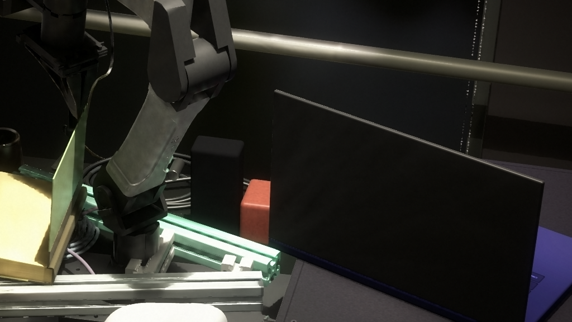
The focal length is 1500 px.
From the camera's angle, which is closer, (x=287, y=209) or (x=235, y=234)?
(x=287, y=209)

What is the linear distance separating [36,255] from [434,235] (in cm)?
53.5

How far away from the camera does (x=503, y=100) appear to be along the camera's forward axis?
9.626 feet

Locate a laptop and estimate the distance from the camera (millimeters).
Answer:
[346,222], 1816 millimeters

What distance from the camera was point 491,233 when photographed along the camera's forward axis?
1.698 m

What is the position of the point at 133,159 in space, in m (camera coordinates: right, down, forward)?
(-0.195, -0.002, 1.918)

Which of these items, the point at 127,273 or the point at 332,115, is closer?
the point at 332,115

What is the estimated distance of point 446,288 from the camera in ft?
5.801

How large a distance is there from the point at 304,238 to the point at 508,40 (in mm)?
1132

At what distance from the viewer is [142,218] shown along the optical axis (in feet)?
6.573

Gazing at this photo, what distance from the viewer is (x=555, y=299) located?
180.7 cm

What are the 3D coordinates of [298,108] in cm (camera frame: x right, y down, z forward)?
(1.4, -6.3, 178.8)

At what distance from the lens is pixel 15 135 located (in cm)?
224.1

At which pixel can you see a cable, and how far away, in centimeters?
(82,222), 213.2 centimeters

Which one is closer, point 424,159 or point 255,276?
point 424,159

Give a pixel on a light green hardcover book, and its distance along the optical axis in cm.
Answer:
[26, 202], 205.0 cm

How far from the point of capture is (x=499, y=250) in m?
1.702

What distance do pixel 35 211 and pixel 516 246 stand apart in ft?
2.277

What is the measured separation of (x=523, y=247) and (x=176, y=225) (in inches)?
23.16

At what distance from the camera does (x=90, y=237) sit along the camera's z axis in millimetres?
2093
